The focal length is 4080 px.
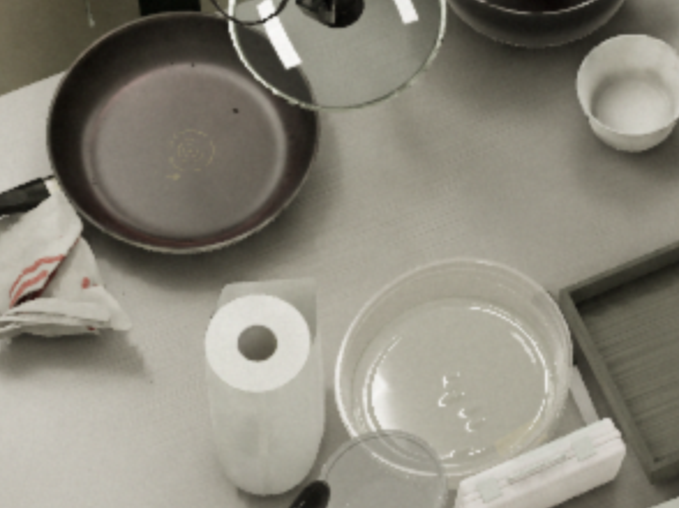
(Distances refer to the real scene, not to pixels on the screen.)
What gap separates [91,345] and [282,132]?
340 mm

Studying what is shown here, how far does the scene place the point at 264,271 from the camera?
15.159ft

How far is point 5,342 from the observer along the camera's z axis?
459.2cm

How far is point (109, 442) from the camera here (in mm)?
4532

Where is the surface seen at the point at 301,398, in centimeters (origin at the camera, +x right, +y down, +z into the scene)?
(-4.0, 15.3, 431.2)

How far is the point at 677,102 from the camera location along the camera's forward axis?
4.670 metres

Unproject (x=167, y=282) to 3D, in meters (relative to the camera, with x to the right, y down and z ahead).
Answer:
(-0.195, 0.033, 4.618)

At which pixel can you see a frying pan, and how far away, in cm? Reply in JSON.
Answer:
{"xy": [185, 160], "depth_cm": 468.3}

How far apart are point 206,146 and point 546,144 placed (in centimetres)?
39.0

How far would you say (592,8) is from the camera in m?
4.658

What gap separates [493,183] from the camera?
15.289ft

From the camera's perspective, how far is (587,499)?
448.0 cm

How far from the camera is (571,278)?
460.2 centimetres
